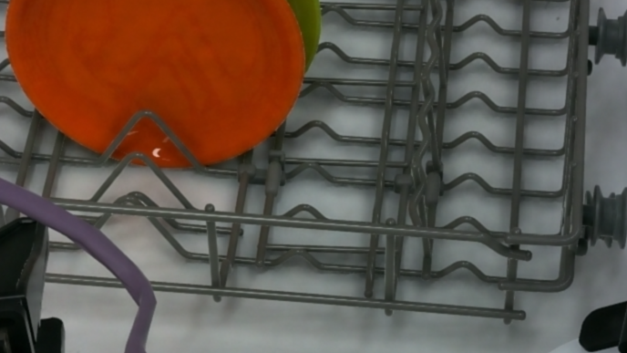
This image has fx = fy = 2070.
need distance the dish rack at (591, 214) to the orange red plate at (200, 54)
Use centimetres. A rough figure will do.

23 centimetres

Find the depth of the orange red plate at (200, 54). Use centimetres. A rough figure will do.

106 centimetres

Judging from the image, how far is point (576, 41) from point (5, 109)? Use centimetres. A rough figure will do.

32 centimetres

